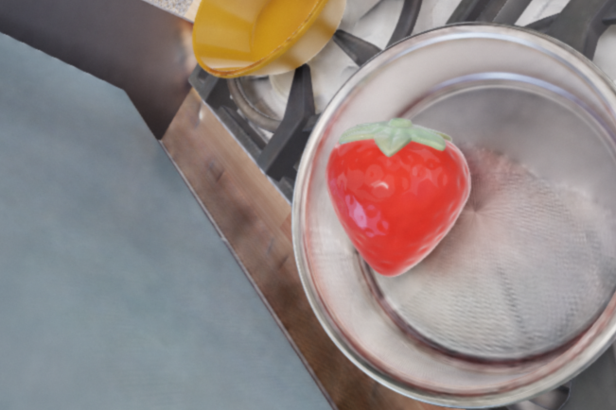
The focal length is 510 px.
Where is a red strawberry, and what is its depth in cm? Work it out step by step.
Location: (378, 206)
Edges: (356, 125), (438, 243)
Size in the image = sqrt((438 - 356)**2 + (243 - 125)**2) = 144 px
Physical size ~ 3.9 cm
Depth = focal length * physical size / size in the image = 510 * 3.9 / 144 = 13.8 cm
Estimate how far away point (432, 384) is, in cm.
12.1
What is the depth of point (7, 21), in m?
0.25
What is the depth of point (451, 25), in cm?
14.0
